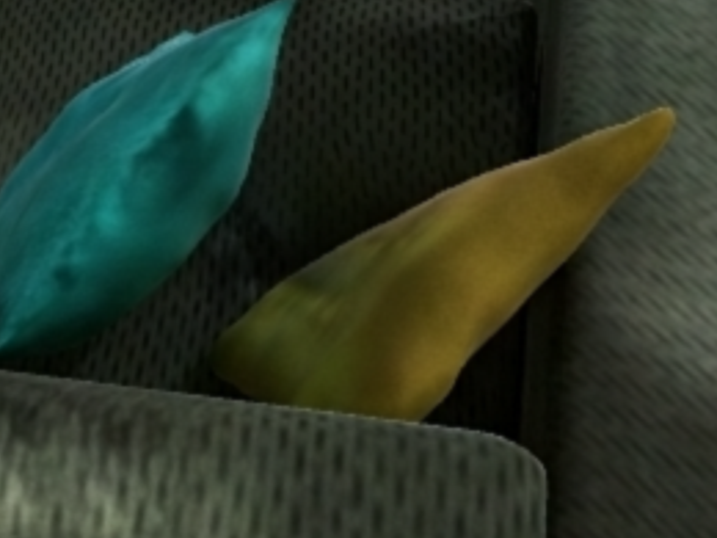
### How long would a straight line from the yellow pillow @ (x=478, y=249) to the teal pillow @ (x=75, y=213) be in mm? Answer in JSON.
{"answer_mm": 251}

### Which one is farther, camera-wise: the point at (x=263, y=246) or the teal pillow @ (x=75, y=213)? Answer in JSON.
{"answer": "point at (x=263, y=246)"}

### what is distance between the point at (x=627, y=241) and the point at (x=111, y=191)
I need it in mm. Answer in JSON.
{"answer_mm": 315}

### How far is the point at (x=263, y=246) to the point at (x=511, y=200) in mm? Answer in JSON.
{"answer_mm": 341}

